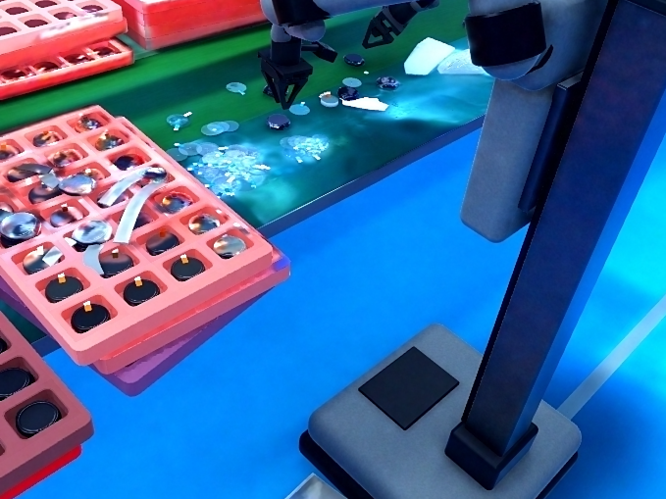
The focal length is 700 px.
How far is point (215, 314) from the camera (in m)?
0.985
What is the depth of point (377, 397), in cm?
159.8
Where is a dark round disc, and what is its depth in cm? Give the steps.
Position in the image: (111, 261)
Endpoints: (102, 269), (128, 255)
Size in pixels = √((128 − 102)² + (269 − 255)²) = 30 px
True size ≈ 4.1 cm
Depth = focal length × true size ÷ size in pixels = 700 × 4.1 ÷ 30 = 95.7 cm
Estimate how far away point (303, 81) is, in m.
1.346
